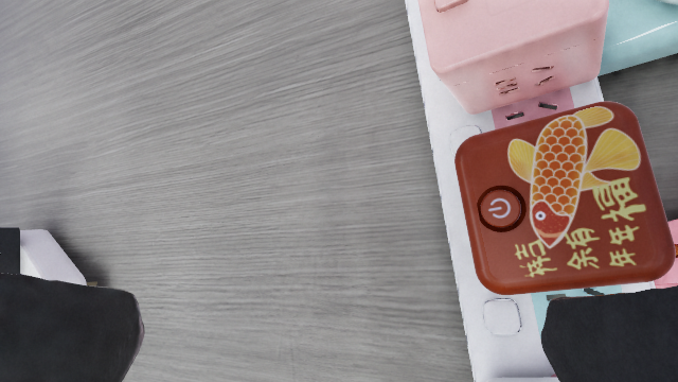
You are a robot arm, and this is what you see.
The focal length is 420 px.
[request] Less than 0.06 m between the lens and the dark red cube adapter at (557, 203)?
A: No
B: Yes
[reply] A
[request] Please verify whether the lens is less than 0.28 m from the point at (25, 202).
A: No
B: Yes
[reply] A
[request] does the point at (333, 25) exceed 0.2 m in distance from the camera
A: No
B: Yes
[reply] B
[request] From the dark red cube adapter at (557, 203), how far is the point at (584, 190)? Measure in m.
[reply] 0.008 m
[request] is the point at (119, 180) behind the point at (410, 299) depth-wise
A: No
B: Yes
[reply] B
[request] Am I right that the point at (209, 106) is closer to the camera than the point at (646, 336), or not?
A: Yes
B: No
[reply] B
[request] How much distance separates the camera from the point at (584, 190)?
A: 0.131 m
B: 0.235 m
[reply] A
